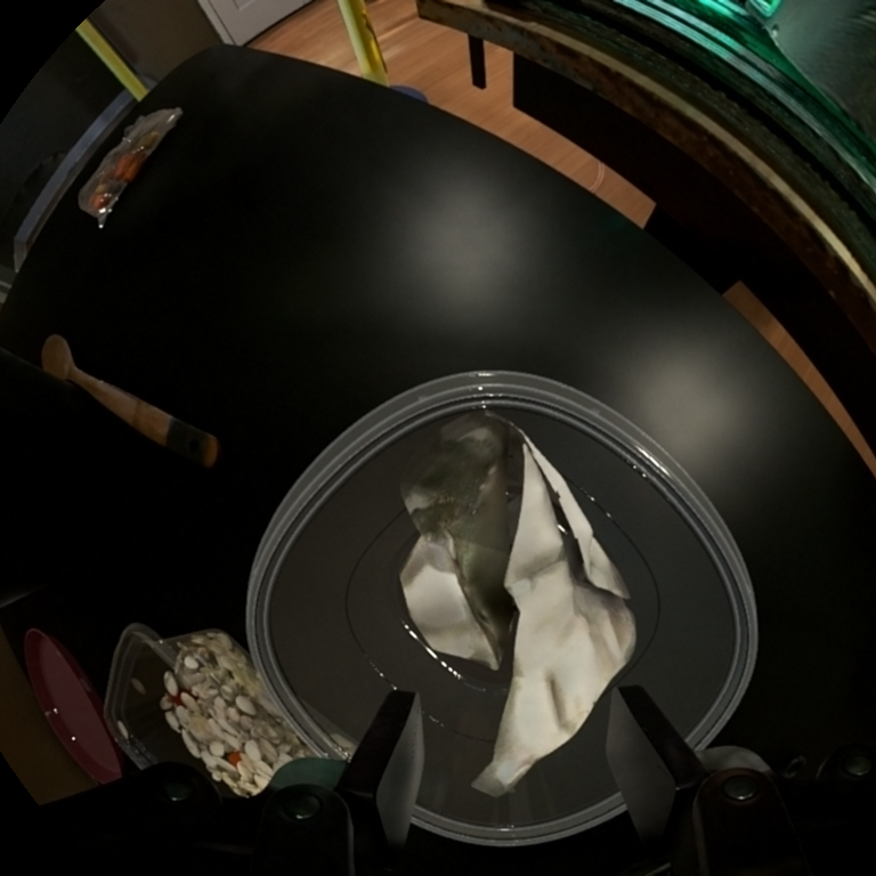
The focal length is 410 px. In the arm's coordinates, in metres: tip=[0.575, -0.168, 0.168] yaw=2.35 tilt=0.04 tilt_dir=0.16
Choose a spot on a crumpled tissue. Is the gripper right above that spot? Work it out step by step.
Crumpled tissue: pixel (460, 493)
Where the gripper would land: (511, 602)
Gap right in the picture ≈ -0.022 m
Gap up in the picture ≈ 0.049 m
Picture right, in the arm's axes = (cos(yaw), sin(yaw)) = (cos(2.35), sin(2.35)) = (-0.703, 0.711)
Picture up, in the arm's axes = (-sin(yaw), cos(yaw)) = (-0.711, -0.703)
Move = gap right · picture right + gap up · picture up = -0.022 · (-0.703, 0.711) + 0.049 · (-0.711, -0.703) = (-0.019, -0.050) m
Goal = tip + move = (0.575, -0.168) + (-0.019, -0.050) = (0.556, -0.218) m
Length of the move = √((-0.019)² + (-0.050)²) = 0.053 m
Lined up (within 0.02 m)? 0.053 ≥ 0.02, so no
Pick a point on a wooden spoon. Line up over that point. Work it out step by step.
Wooden spoon: pixel (202, 451)
Where the gripper would land: (511, 602)
Gap right in the picture ≈ -0.184 m
Gap up in the picture ≈ 0.066 m
Picture right, in the arm's axes = (cos(yaw), sin(yaw)) = (cos(2.35), sin(2.35)) = (-0.703, 0.711)
Picture up, in the arm's axes = (-sin(yaw), cos(yaw)) = (-0.711, -0.703)
Move = gap right · picture right + gap up · picture up = -0.184 · (-0.703, 0.711) + 0.066 · (-0.711, -0.703) = (0.082, -0.177) m
Goal = tip + move = (0.575, -0.168) + (0.082, -0.177) = (0.657, -0.345) m
Length of the move = √(0.082² + (-0.177)²) = 0.195 m
Lined up before the move (within 0.02 m)? 0.195 ≥ 0.02, so no
